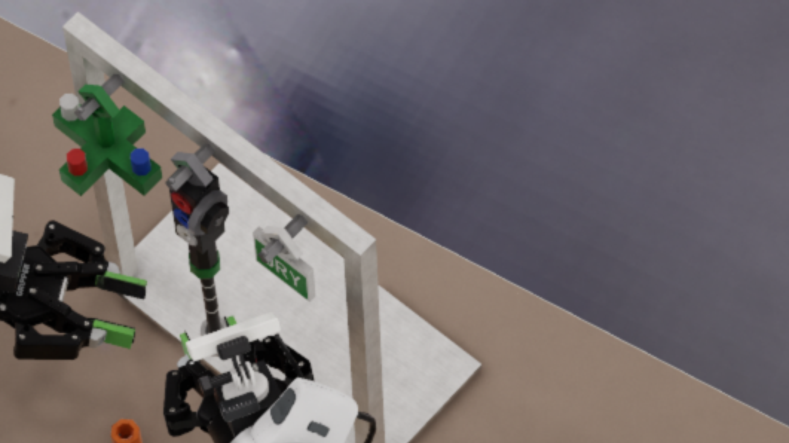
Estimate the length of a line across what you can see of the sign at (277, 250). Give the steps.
Actual span ≈ 6.6 cm
Edges: (253, 231), (314, 279)
Span in the image = √((314 − 253)² + (279 − 231)²) = 78 px
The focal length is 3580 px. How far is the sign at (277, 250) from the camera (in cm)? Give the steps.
Distance from the camera = focal length × actual span / span in the image = 3580 × 6.6 / 78 = 302.9 cm
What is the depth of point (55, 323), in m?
3.284
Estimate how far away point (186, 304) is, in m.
3.474
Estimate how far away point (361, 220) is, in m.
3.520
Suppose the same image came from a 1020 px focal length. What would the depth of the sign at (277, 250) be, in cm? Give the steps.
Distance from the camera = focal length × actual span / span in the image = 1020 × 6.6 / 78 = 86.3 cm
